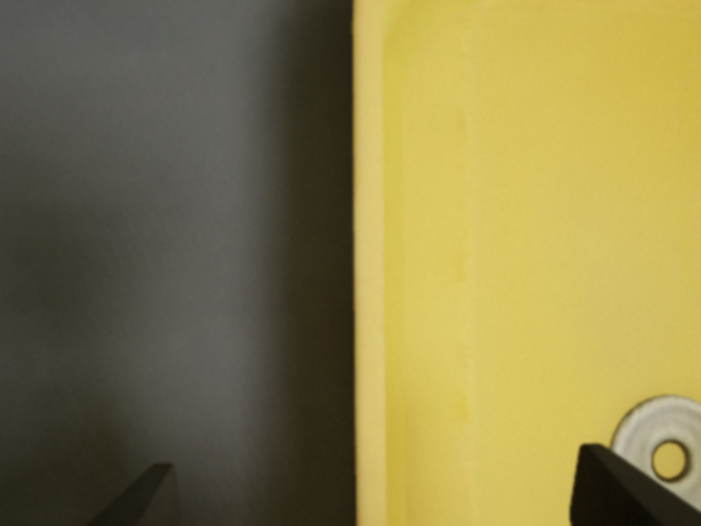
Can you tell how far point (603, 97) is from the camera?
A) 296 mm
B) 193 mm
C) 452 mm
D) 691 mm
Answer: B
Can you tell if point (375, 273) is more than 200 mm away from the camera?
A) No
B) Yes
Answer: A
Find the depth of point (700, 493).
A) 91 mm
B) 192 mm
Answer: B
